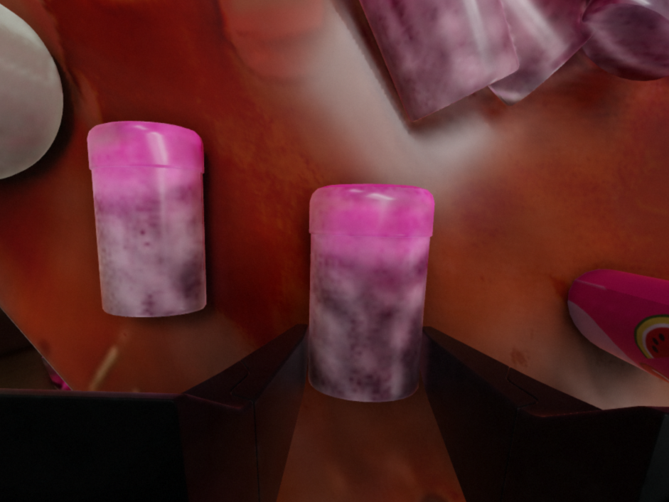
> 4 centimetres: is the pink cylinder at pixel (640, 337) farther than that from the camera? (yes/no)
Yes.
> i need the depth for point (200, 275)
That's 11.0 centimetres.
> Point (284, 389) is how far from the camera?
Depth: 7.4 centimetres.
> Tell me the distance from the viewpoint to the bare tube at pixel (378, 278).
That's 8.7 centimetres.
